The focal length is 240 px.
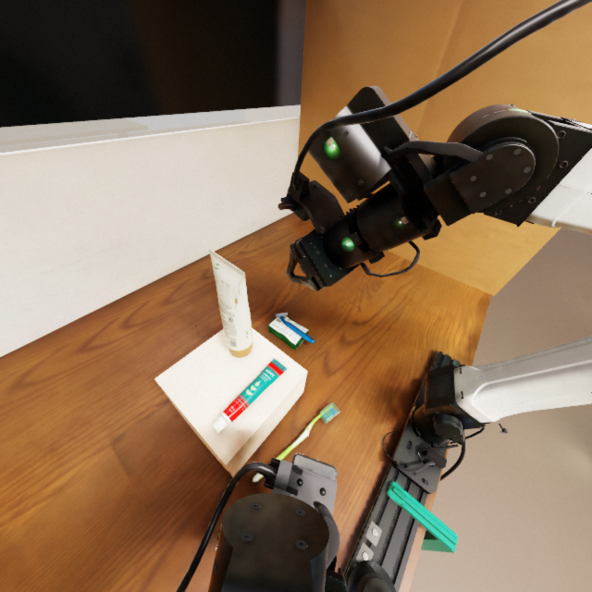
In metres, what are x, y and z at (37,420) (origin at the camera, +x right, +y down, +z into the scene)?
(-0.470, 0.226, 0.430)

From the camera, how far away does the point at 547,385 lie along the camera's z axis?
25.7cm

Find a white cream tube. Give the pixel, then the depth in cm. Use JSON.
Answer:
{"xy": [230, 285], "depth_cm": 32.9}

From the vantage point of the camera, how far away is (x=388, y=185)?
209mm

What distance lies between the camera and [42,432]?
0.417 meters

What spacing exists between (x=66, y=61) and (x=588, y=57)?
38.30 inches

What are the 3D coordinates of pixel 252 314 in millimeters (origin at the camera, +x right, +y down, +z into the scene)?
(-117, 49, 643)

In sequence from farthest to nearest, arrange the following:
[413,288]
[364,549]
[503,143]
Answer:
1. [413,288]
2. [364,549]
3. [503,143]

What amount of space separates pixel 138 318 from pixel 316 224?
1.841 ft

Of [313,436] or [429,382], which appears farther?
[313,436]

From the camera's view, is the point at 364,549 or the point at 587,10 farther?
the point at 587,10

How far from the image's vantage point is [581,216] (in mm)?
157

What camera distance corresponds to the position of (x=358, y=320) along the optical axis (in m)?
0.652

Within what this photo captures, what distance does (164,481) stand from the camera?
38.0 centimetres

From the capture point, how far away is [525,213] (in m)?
0.162

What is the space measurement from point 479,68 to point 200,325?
2.932 feet

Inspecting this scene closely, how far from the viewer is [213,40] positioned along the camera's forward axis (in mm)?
584

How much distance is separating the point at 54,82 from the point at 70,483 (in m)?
0.686
